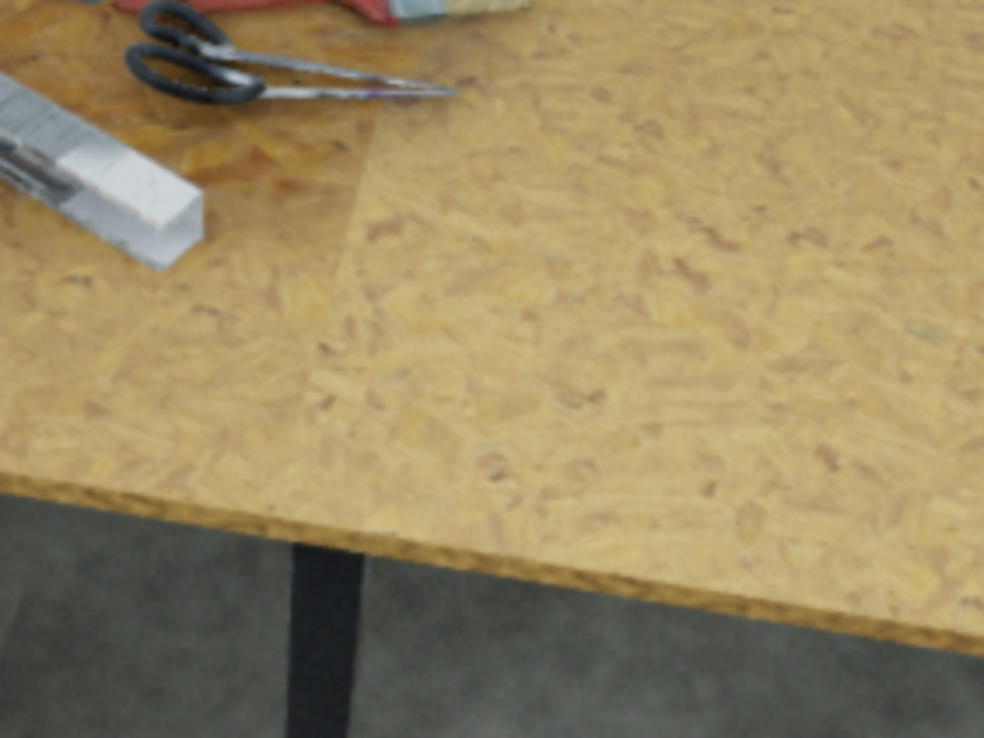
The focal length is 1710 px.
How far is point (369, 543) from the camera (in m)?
0.82
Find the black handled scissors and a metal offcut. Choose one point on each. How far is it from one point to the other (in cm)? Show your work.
Black handled scissors: pixel (134, 68), depth ≈ 94.4 cm
Metal offcut: pixel (159, 201), depth ≈ 87.8 cm
Difference in the image plane ≈ 8.6 cm
Depth difference = 94.4 - 87.8 = 6.6 cm
Total distance = √(difference in the image plane² + depth difference²) = √(8.6² + 6.6²) = 10.8 cm
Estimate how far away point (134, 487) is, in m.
0.81
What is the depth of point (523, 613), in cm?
173.2
